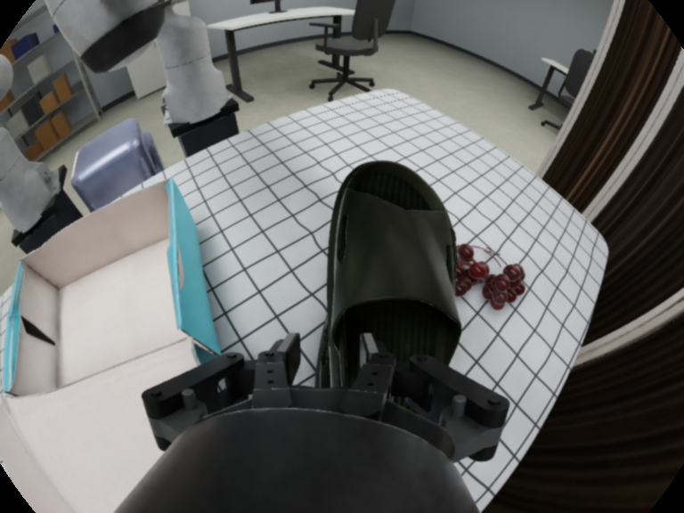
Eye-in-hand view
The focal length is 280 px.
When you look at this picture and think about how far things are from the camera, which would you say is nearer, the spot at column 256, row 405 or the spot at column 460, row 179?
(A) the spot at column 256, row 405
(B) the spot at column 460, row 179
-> A
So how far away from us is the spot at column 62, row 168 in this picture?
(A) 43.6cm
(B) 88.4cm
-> A
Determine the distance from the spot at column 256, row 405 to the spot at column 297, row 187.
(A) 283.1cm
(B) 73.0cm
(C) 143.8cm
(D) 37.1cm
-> D
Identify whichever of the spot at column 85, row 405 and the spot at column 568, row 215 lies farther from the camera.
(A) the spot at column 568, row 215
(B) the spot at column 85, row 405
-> A
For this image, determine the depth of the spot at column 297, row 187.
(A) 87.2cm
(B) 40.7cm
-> B
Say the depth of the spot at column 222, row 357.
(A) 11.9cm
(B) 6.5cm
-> A
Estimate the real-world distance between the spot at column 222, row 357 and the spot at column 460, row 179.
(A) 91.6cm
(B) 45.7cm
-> B
